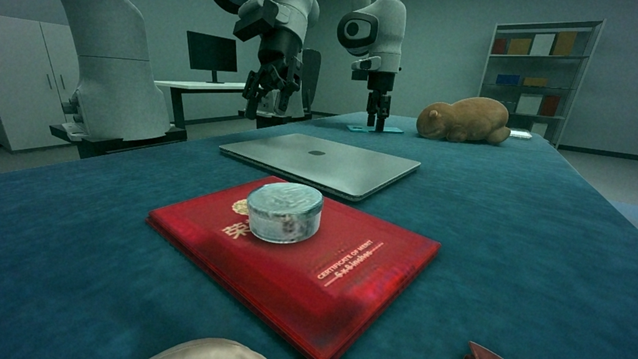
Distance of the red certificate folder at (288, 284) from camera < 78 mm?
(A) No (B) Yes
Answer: A
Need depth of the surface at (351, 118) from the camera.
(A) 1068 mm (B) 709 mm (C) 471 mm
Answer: A
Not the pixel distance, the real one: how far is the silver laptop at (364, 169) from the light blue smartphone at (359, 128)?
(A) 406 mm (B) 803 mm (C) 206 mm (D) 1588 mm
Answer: A
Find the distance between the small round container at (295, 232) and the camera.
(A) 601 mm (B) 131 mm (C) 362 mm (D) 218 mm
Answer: D
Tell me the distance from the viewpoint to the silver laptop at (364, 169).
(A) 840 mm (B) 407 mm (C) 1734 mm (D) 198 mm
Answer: B
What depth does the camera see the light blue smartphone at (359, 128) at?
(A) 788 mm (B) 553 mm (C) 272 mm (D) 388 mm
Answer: A
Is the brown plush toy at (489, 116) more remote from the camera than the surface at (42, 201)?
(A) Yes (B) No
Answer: A
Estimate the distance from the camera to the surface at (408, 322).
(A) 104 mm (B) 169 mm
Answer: B
